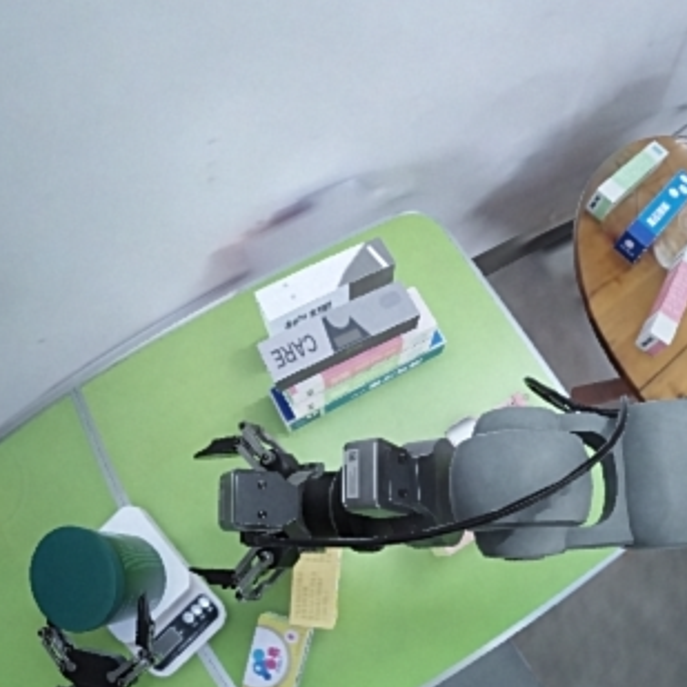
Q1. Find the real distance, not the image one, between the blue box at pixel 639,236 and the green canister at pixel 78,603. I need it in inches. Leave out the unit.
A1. 34.5

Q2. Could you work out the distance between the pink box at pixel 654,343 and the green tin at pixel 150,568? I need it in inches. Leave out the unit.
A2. 28.8

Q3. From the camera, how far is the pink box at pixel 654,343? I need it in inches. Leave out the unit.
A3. 28.6

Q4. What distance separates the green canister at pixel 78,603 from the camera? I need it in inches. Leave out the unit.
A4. 18.6

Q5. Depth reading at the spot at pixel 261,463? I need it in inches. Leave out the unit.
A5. 17.3

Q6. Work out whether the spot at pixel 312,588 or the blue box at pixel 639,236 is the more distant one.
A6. blue box at pixel 639,236

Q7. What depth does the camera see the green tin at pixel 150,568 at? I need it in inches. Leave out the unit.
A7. 22.8

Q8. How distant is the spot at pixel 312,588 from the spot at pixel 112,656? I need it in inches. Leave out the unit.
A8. 9.4

